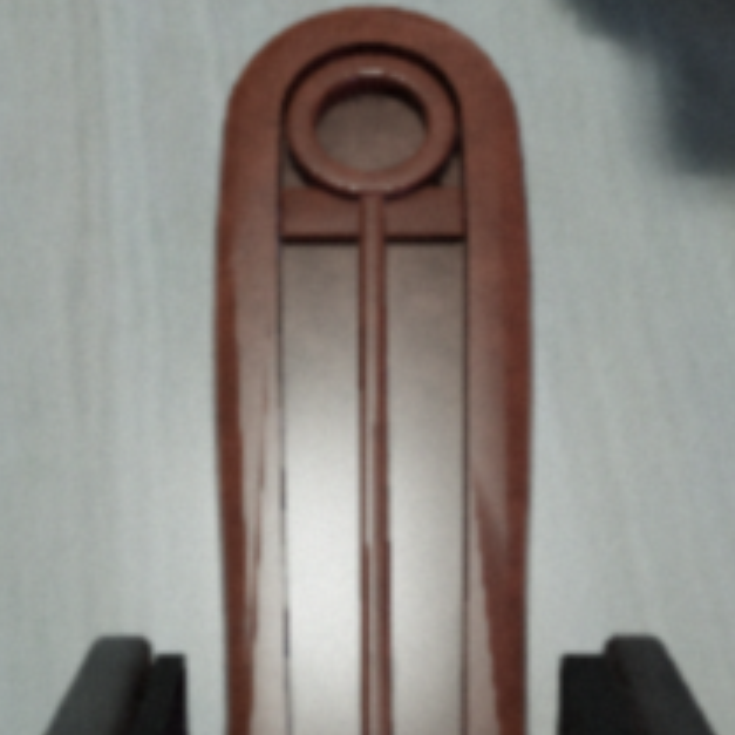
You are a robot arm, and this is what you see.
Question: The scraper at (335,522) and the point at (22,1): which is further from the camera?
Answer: I'd go with the point at (22,1).

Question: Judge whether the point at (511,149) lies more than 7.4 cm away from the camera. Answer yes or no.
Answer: yes

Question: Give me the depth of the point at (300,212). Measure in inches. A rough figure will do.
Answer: It's about 4 in away.

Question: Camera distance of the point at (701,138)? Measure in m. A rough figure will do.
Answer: The camera is 0.25 m from the point at (701,138).

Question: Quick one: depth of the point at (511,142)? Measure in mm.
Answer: It's roughly 112 mm from the lens.

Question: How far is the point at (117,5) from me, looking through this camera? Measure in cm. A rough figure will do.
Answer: Close to 26 cm.

